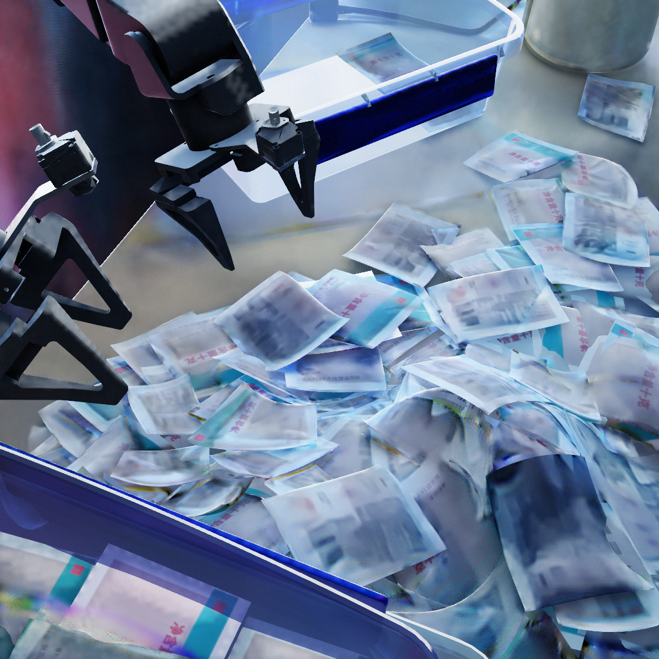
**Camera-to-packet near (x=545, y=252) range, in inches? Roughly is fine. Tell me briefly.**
I'd say 35 inches.

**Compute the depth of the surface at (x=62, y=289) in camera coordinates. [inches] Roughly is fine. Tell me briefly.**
About 61 inches from the camera.

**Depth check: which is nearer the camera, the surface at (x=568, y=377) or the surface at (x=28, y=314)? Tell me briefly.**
Going with the surface at (x=568, y=377).

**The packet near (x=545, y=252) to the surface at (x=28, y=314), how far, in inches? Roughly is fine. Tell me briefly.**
Just about 40 inches.

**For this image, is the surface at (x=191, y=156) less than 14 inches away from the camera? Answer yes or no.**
No.

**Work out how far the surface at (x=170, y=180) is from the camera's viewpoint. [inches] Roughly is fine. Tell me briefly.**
It's about 29 inches away.

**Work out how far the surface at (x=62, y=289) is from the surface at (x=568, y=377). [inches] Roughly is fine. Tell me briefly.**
The distance is about 40 inches.

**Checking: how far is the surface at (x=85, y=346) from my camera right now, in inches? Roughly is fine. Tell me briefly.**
Somewhere near 21 inches.

